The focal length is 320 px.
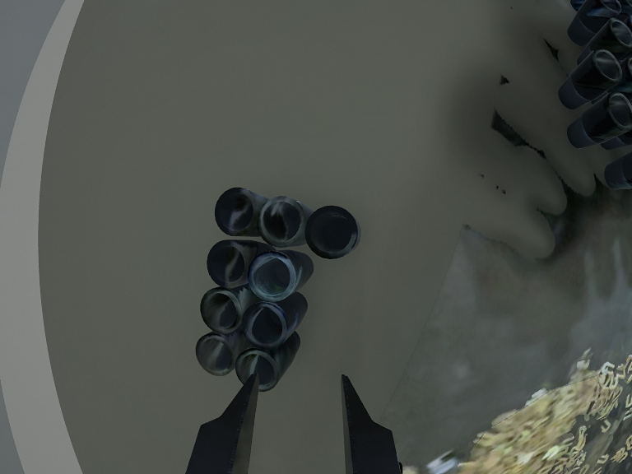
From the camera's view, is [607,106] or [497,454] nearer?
[607,106]

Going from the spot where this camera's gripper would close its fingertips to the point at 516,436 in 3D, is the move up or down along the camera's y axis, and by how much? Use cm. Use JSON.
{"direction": "down", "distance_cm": 8.1}

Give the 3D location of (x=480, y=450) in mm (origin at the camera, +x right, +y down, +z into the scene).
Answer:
(114, 147, 167)

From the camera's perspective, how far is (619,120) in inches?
4.73

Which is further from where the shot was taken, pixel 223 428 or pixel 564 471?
pixel 564 471

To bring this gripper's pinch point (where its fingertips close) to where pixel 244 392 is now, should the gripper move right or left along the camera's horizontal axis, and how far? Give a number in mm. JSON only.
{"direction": "left", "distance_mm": 19}

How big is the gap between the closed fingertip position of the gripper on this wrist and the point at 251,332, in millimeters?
42

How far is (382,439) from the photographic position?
81 millimetres

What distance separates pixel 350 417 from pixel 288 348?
0.081 metres

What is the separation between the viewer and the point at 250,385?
108 millimetres

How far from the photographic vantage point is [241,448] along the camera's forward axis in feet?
0.271

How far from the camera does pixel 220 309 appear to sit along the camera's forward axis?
0.168m

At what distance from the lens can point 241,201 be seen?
168 mm

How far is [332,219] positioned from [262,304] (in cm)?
5.9

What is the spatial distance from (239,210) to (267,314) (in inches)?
2.39

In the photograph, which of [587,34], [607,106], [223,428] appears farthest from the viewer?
[587,34]

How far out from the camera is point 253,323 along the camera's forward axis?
0.513 ft

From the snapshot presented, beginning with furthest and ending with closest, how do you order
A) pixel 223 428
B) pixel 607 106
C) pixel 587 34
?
pixel 587 34, pixel 607 106, pixel 223 428

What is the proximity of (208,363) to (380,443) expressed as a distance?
0.359 ft

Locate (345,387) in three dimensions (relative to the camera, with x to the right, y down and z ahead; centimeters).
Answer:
(1.1, 5.5, 10.8)

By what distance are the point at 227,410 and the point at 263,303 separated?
60 mm

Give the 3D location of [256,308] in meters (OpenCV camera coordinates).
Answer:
(-0.028, 0.034, 0.148)

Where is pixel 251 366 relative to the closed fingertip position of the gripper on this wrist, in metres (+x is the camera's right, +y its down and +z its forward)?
(-0.028, 0.014, 0.042)

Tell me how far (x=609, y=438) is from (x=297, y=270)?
28.8 centimetres

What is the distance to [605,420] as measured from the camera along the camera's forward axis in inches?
5.81

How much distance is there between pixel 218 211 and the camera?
15.2 cm

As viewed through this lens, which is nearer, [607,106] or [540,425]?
[607,106]
